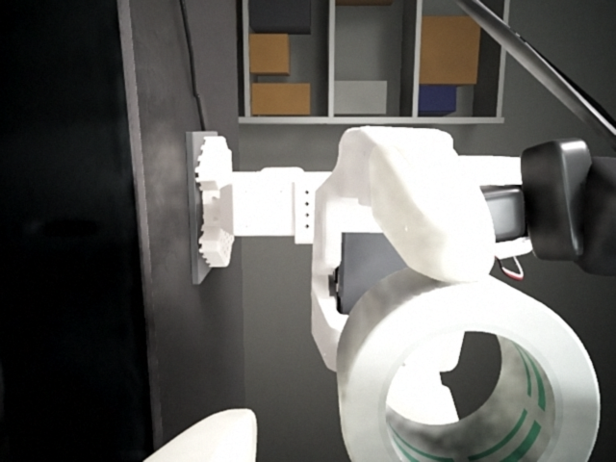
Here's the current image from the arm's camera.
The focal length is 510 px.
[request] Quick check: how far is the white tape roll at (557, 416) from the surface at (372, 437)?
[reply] 2.9 centimeters
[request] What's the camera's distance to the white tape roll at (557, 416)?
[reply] 7.9 centimeters
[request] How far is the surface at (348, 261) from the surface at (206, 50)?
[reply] 36.7 centimeters
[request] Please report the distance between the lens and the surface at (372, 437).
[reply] 8.0 centimeters
